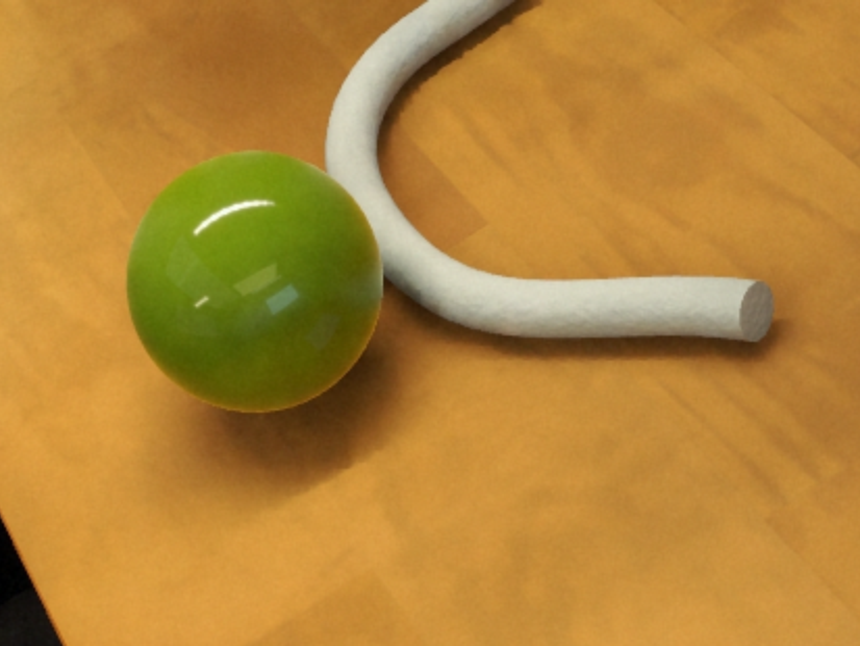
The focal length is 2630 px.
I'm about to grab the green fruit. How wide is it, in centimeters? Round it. 6
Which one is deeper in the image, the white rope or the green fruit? white rope
